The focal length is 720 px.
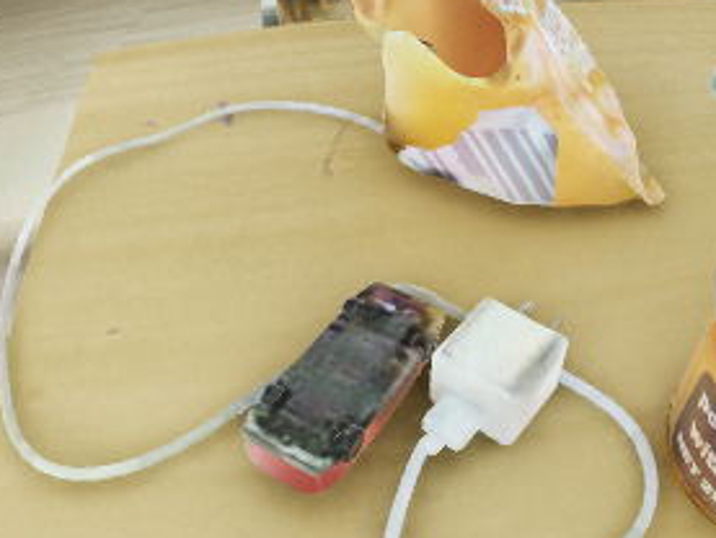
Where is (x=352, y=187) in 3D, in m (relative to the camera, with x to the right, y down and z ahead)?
(-0.002, -0.035, 0.308)

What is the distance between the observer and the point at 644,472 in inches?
7.85

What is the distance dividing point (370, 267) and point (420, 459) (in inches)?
3.66

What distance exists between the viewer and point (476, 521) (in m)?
0.196

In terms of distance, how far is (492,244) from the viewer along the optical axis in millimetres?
278

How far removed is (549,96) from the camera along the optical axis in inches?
10.31

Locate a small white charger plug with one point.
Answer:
[487, 376]

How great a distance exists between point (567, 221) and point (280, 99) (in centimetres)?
16.3

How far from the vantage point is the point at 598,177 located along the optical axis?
27.7cm

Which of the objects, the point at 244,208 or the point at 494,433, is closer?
the point at 494,433

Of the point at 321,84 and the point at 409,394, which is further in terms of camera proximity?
the point at 321,84

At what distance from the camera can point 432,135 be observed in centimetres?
28.0

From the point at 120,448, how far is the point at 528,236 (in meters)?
0.172

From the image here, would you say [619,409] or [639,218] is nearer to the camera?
[619,409]

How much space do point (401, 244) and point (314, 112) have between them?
0.107 meters

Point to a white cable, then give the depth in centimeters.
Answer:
(456, 428), 20.1 centimeters

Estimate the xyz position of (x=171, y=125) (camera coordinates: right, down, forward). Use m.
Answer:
(-0.095, -0.072, 0.351)

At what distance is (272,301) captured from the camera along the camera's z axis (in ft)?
0.860

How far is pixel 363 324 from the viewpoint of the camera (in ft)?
0.745

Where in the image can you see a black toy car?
(324, 433)

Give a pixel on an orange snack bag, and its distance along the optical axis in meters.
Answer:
[461,112], 0.265 meters
